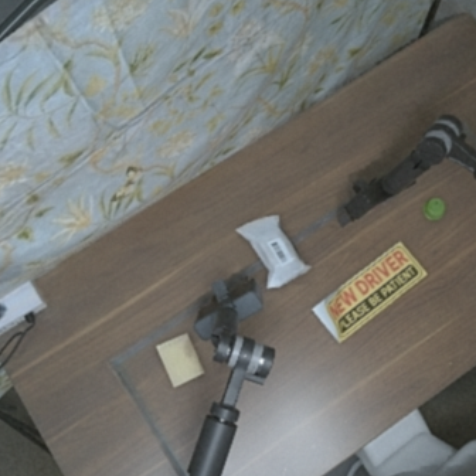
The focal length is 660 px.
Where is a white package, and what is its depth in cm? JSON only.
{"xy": [271, 255], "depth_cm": 154.1}
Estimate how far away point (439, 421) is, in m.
2.31
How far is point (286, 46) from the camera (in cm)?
127.5
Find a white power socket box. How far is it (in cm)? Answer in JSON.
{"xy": [10, 308], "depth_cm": 149.4}
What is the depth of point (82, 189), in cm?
118.3
